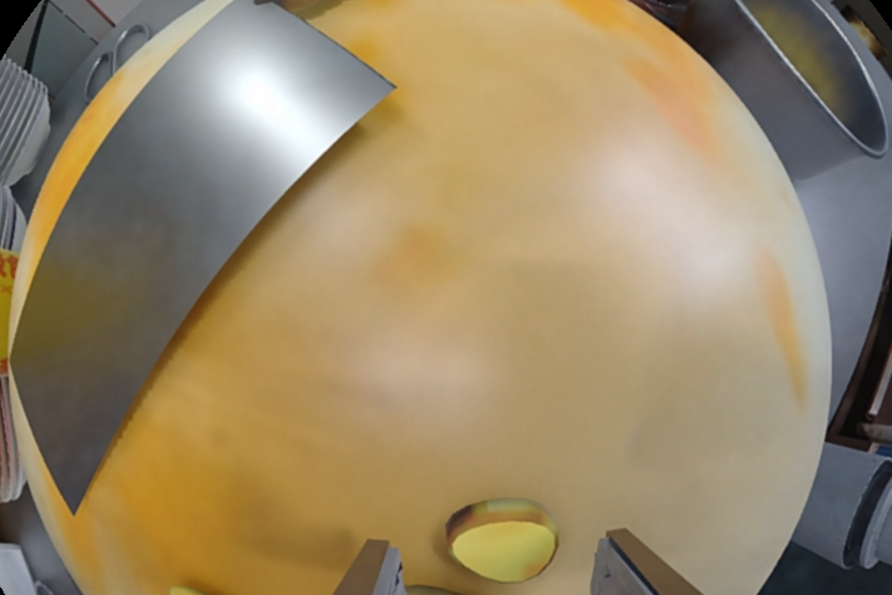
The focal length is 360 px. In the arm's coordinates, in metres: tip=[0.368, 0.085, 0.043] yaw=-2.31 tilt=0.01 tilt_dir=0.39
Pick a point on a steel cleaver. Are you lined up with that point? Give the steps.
Steel cleaver: pixel (124, 266)
Spot straight below the gripper: (494, 545)
Gap right in the image ≈ -0.107 m
Gap up in the image ≈ 0.067 m
Image right, in the arm's axes = (cos(yaw), sin(yaw)) = (cos(-2.31), sin(-2.31)) = (-0.674, -0.739)
Image up, in the arm's axes = (-sin(yaw), cos(yaw)) = (0.739, -0.674)
Move = gap right × image right + gap up × image up = -0.107 × (-0.674, -0.739) + 0.067 × (0.739, -0.674) = (0.122, 0.034) m
New position = tip + move = (0.368, 0.085) + (0.122, 0.034) = (0.490, 0.119) m
Distance to move = √(0.122² + 0.034²) = 0.127 m
Lined up (within 0.02 m)? 0.127 ≥ 0.02, so no
